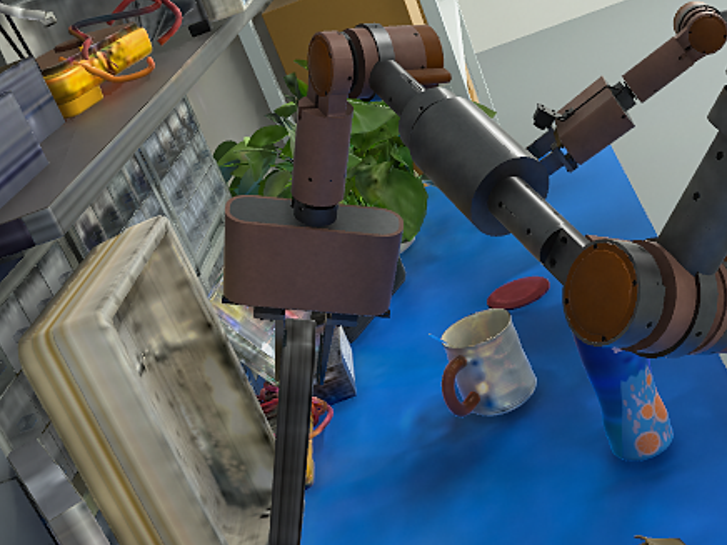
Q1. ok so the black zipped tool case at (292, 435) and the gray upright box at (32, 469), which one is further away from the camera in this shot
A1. the black zipped tool case

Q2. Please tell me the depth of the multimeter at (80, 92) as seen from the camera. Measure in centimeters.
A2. 110.5 cm

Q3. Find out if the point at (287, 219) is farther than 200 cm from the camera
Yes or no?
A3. no

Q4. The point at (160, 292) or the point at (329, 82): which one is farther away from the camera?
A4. the point at (160, 292)

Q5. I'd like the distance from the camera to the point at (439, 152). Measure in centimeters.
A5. 74.5 cm

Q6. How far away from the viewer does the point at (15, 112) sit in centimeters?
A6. 88.0 cm

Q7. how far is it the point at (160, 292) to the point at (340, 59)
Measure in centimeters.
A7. 37.2 cm

